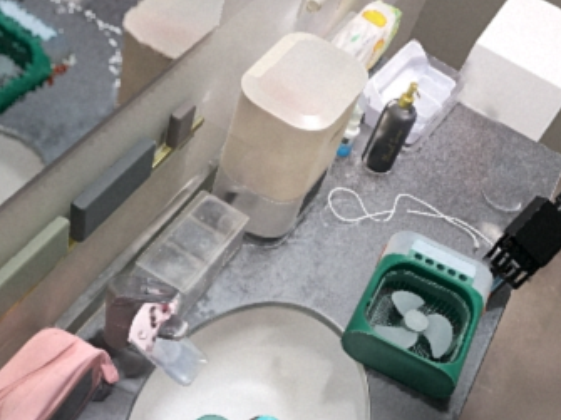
The long grey block at x=20, y=273 is at a depth of 0.9 metres.
In the depth comparison of point x=365, y=30 and the fan at x=439, y=335, the closer one is the fan at x=439, y=335.
Point x=483, y=199 has a depth from the camera of 1.7 metres.
The depth at point x=298, y=71 is 1.3 metres.
Point x=236, y=133 sits deeper in the scene than point x=89, y=0, by 0.5 metres.
